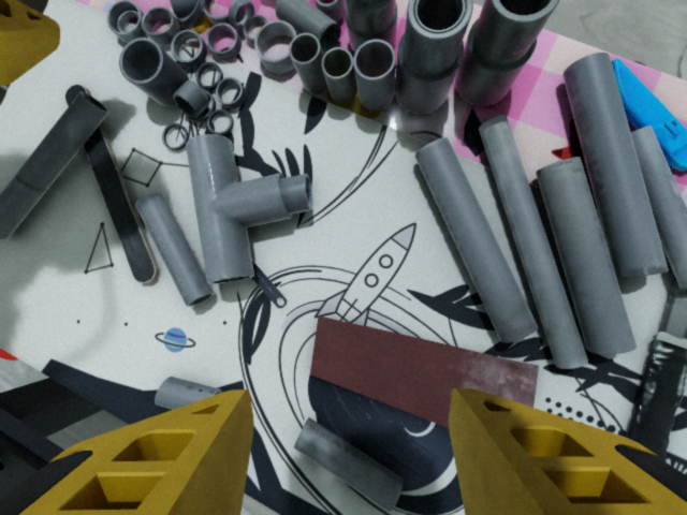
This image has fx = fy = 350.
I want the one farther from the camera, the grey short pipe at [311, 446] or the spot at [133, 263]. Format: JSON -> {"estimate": "spot at [133, 263]"}
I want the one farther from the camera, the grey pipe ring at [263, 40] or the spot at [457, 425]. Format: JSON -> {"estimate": "grey pipe ring at [263, 40]"}
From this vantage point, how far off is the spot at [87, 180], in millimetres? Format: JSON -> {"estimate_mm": 298}
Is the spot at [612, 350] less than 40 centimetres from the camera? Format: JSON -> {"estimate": true}
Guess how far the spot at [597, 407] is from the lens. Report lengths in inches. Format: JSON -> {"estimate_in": 9.5}
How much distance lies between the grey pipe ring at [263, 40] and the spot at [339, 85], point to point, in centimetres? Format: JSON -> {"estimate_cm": 8.3}
